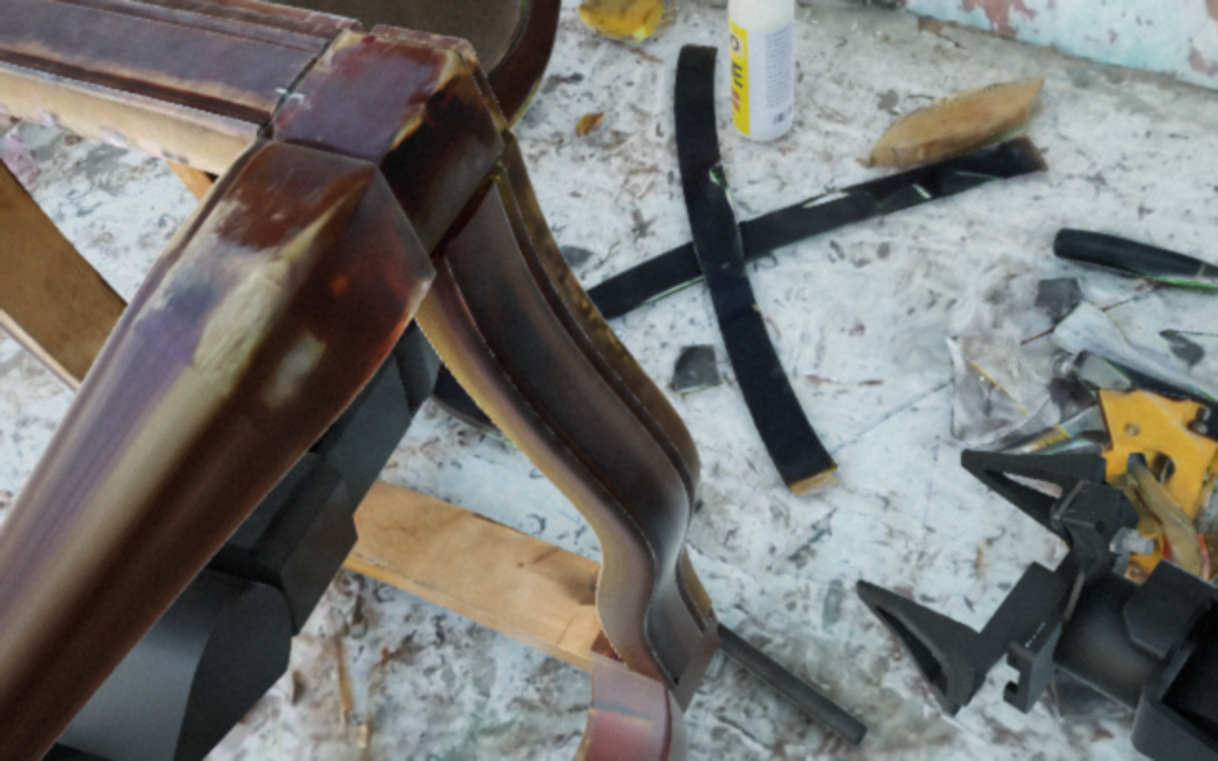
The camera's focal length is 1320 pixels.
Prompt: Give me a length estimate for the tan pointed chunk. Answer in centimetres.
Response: 16.2

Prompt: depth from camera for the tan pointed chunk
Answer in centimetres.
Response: 114.5

